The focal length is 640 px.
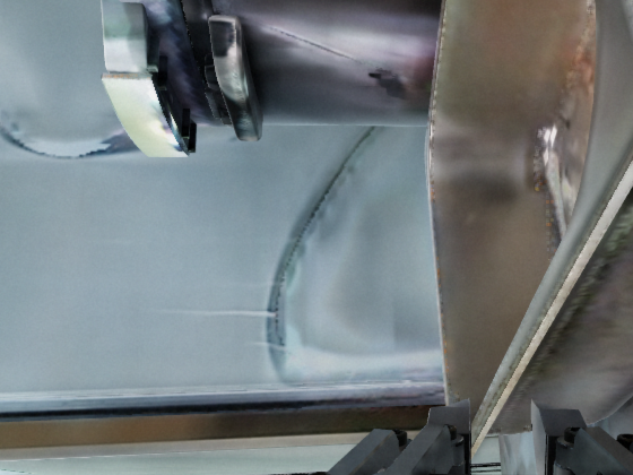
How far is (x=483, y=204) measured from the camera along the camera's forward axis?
0.478m

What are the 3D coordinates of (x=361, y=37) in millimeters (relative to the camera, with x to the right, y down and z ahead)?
(41, -155, 547)

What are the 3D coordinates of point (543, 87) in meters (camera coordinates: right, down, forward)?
(0.157, -0.102, 0.442)

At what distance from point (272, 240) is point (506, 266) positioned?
1.342 ft

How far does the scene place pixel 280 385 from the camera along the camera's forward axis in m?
0.739

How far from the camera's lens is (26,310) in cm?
79.4

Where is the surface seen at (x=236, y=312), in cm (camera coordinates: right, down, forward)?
(-8.7, 9.1, 77.7)

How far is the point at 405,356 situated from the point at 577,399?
451 millimetres

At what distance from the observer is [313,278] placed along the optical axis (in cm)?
78.8

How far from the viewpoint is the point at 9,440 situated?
0.741m

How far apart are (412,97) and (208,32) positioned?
0.176 metres

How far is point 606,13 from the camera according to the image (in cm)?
14.2

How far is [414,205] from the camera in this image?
81.9 centimetres

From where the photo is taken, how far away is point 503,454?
64.1 centimetres

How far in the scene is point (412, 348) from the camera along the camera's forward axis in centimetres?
74.3

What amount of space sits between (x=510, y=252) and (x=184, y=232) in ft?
1.543
